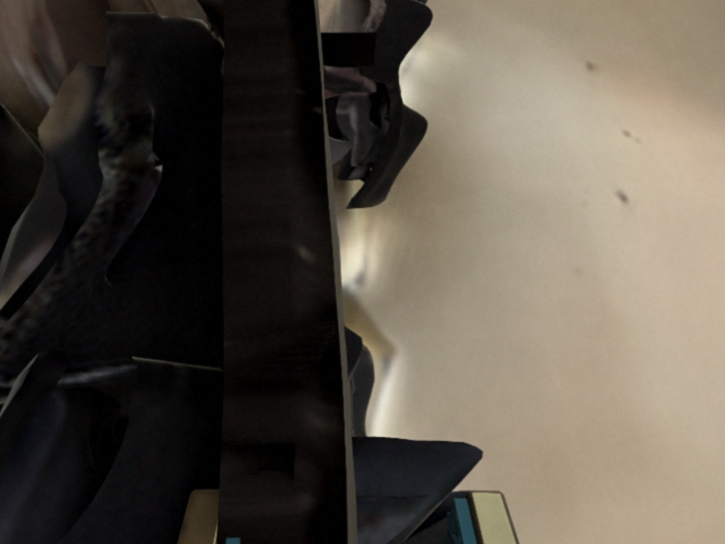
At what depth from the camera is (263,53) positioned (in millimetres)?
130

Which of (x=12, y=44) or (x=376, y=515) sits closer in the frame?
(x=12, y=44)

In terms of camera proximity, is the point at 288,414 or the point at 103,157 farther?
the point at 103,157

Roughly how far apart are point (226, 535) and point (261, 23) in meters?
0.097

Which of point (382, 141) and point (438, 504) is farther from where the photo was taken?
point (382, 141)

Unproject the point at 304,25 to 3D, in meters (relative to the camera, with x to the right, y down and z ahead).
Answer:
(-0.012, -0.051, 0.134)

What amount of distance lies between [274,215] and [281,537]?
5.3 cm

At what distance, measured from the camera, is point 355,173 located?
13.40 inches

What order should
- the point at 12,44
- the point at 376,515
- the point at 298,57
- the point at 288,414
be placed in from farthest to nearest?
the point at 376,515, the point at 12,44, the point at 298,57, the point at 288,414

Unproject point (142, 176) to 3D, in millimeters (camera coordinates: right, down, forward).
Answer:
(-50, -22, 146)

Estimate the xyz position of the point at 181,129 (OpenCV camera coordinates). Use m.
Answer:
(-0.048, -0.038, 0.170)

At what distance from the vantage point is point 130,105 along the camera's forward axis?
6.19 inches

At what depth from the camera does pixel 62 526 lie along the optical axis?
0.142 m

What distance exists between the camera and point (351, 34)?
21.5 centimetres

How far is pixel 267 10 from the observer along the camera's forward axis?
134 millimetres

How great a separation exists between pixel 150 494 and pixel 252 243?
4.9 centimetres

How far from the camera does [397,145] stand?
1.096ft

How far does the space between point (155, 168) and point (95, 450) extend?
0.073 meters

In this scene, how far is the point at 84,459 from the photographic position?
14.5cm

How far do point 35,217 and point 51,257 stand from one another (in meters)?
0.019

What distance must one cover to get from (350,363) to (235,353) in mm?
107

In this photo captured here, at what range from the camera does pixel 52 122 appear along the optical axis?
0.168m

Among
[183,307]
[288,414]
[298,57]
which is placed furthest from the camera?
[183,307]
